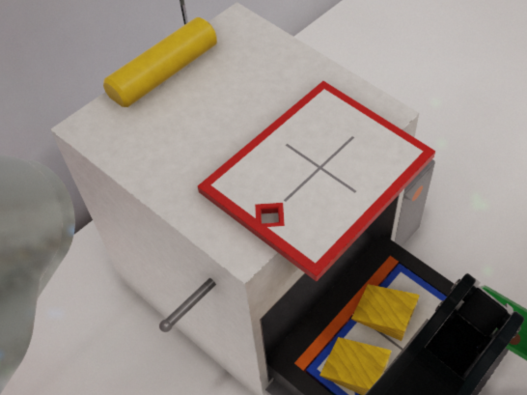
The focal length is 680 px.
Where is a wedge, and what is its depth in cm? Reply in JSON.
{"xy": [395, 310], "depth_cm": 44.2}
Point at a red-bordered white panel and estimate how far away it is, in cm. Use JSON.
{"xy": [283, 172], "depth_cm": 35.5}
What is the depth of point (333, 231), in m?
0.34
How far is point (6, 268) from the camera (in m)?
0.12
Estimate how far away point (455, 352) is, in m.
0.23
